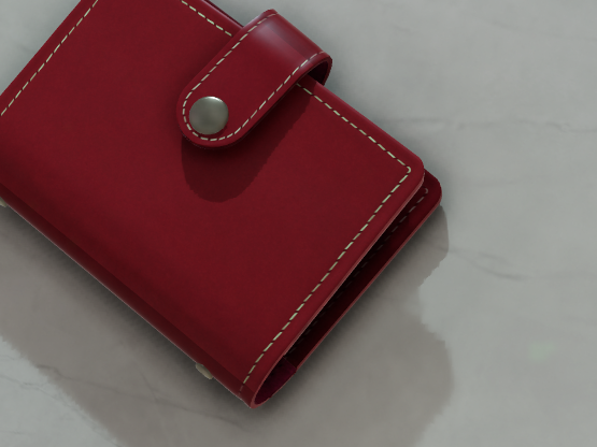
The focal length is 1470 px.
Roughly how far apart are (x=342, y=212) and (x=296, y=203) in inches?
0.47

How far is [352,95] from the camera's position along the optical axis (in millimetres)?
384

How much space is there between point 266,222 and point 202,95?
37 millimetres

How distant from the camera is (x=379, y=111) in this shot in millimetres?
382

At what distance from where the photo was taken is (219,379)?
0.358 metres

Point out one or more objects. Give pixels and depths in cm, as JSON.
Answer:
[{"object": "red card holder", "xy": [214, 121], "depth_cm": 36.3}]

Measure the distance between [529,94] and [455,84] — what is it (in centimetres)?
1.9

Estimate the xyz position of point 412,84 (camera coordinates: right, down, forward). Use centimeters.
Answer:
(3.0, -3.6, 38.2)

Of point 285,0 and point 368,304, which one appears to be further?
point 285,0

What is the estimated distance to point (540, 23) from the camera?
37.8 centimetres

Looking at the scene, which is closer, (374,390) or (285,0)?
(374,390)

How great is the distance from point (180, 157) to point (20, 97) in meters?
0.048

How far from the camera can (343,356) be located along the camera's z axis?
1.203 feet

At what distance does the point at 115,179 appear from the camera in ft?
1.219

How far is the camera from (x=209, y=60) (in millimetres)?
375

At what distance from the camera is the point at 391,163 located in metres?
0.356

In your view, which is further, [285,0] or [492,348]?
[285,0]

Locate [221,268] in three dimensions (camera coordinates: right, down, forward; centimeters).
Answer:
(-1.9, 1.1, 35.9)
